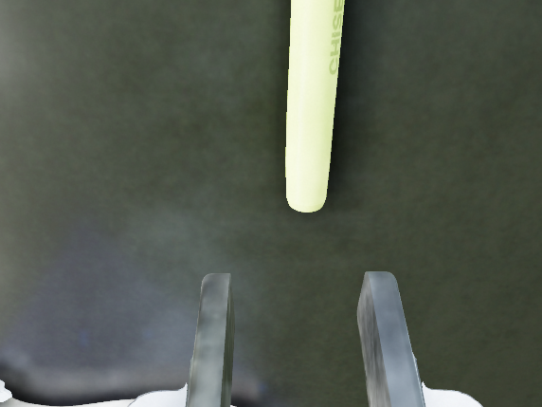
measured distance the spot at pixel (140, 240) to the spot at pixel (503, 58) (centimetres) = 13.1
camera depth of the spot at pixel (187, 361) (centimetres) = 20.4
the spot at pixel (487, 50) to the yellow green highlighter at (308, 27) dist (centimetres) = 5.5
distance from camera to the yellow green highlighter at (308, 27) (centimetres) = 12.7
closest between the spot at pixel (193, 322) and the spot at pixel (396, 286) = spot at pixel (396, 286)
